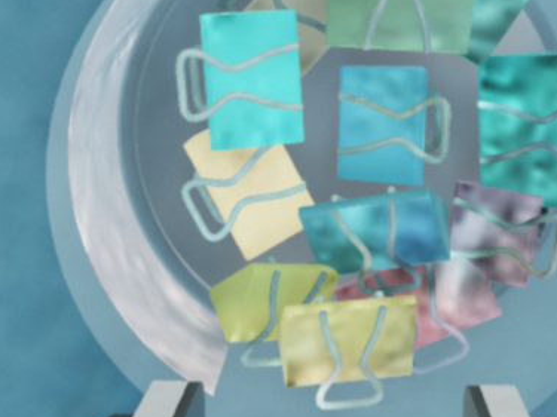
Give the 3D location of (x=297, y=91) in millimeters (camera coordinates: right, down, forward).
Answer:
(4, -23, 210)

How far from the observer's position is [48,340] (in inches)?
9.91

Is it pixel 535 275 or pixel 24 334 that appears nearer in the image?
pixel 535 275

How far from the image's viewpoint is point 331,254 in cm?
22.5

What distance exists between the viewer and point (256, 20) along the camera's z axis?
0.20m

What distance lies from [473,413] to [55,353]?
135mm

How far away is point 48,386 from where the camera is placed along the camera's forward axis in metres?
0.25

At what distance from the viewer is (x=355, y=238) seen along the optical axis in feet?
0.72

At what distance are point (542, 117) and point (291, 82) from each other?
0.174ft

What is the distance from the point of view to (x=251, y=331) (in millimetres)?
225

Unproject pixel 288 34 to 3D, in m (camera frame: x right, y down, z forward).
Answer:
(0.002, -0.034, 0.207)

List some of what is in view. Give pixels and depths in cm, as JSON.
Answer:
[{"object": "binder clip", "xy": [360, 327], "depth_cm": 21.0}]

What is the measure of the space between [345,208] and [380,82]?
0.091ft

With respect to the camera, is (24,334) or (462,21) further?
(24,334)

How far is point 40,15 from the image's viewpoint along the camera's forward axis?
0.24 metres

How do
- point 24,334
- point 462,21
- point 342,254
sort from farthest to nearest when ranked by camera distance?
point 24,334 → point 342,254 → point 462,21

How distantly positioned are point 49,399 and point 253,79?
0.10 metres

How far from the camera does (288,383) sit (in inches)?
8.40
